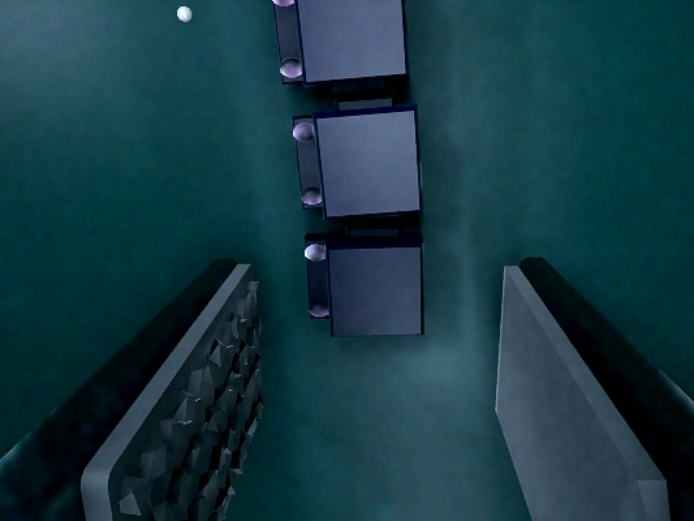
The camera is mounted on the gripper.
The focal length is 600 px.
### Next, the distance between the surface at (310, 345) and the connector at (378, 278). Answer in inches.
Estimated: 0.9 inches.

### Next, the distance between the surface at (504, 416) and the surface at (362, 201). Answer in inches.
Estimated: 1.5 inches.

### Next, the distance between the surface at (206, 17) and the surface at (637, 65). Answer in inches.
Estimated: 2.6 inches.

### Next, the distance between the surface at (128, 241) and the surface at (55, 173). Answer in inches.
Estimated: 0.6 inches.

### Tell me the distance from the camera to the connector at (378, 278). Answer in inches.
Its depth is about 3.5 inches.

